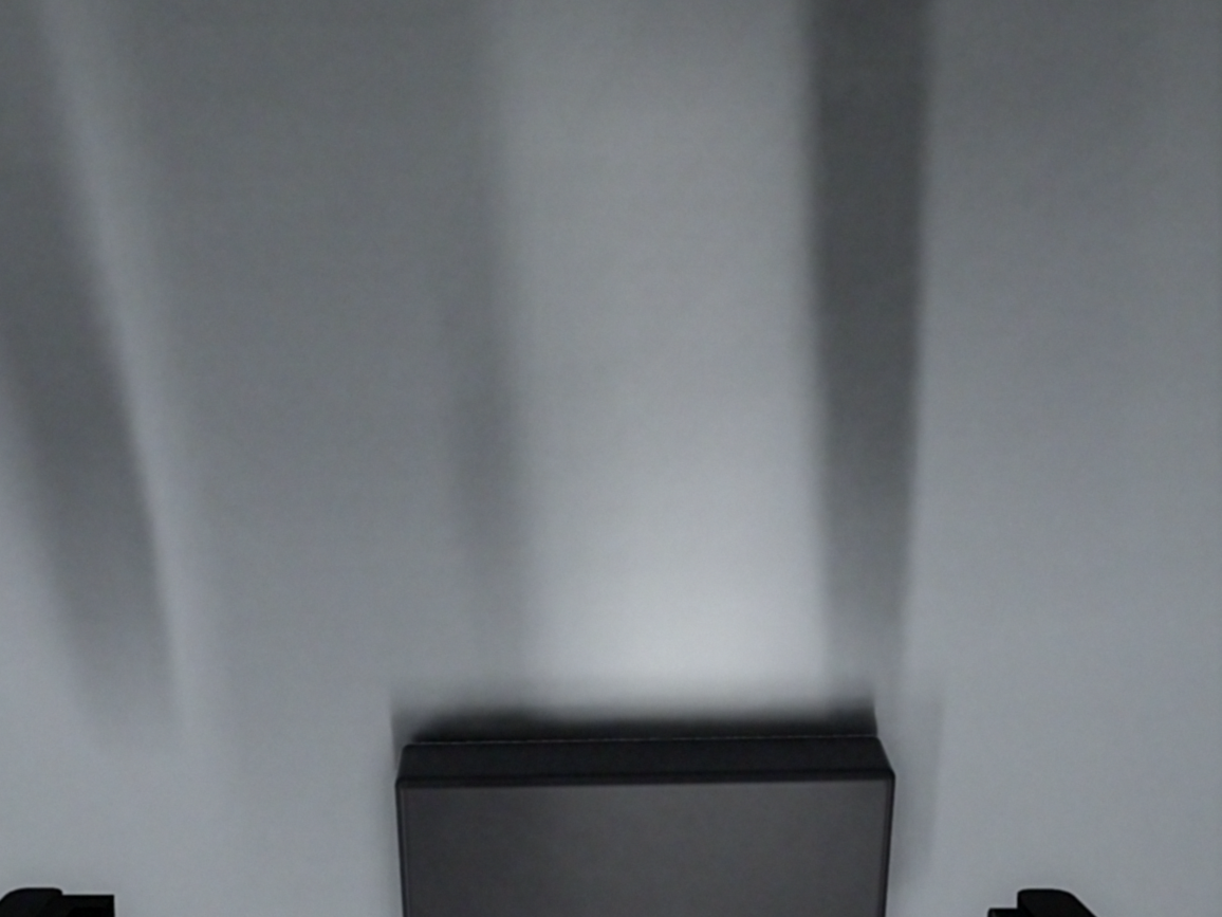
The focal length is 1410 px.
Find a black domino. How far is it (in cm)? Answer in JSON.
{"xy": [660, 854], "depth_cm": 12.2}
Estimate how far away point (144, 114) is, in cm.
10.8
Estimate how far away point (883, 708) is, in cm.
12.6
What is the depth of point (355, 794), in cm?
12.9
